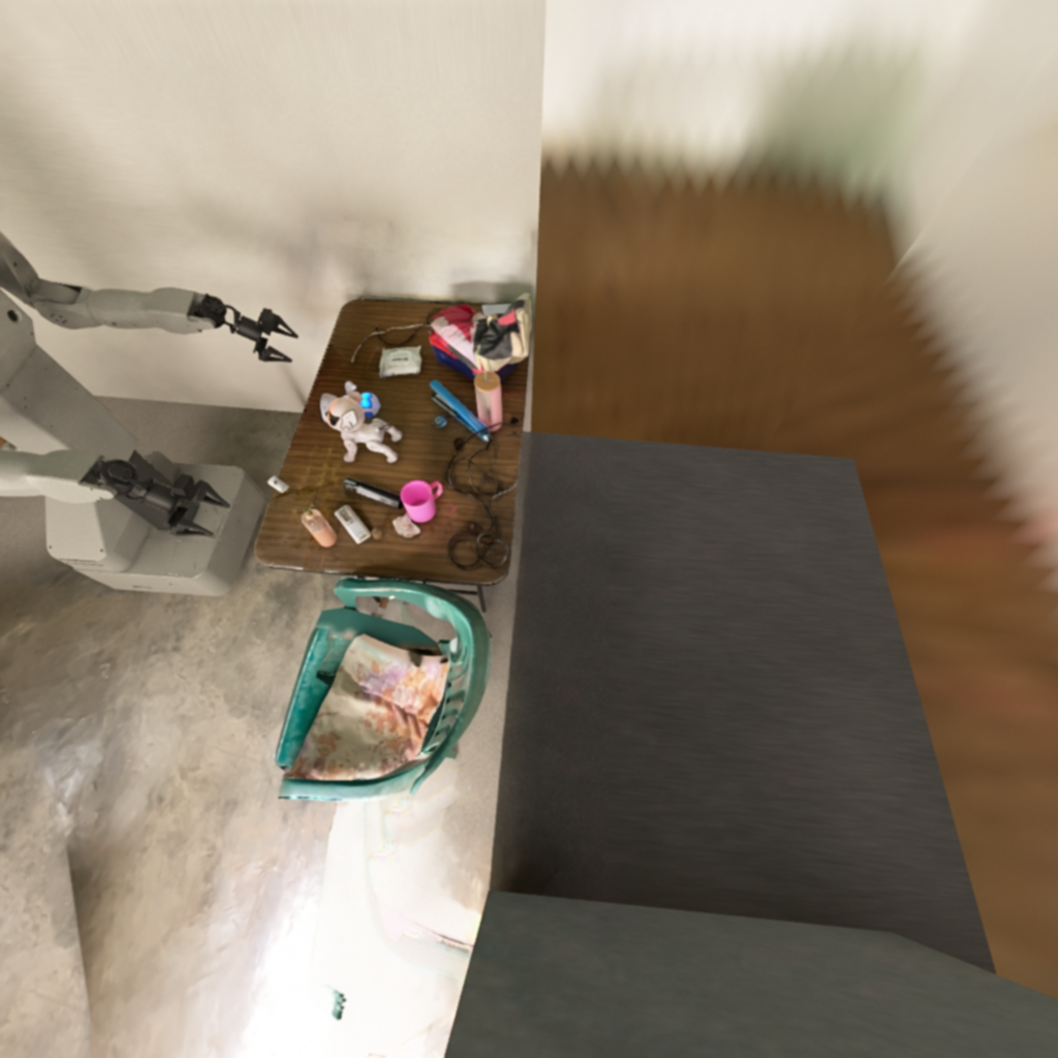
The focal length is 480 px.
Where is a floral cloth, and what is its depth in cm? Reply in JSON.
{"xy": [383, 687], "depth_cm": 133.4}
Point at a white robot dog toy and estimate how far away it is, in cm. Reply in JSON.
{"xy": [354, 432], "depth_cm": 138.5}
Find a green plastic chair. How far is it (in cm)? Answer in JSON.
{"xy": [327, 639], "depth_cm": 137.4}
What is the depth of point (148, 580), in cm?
180.1
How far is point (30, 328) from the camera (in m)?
1.172
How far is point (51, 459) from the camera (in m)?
1.068
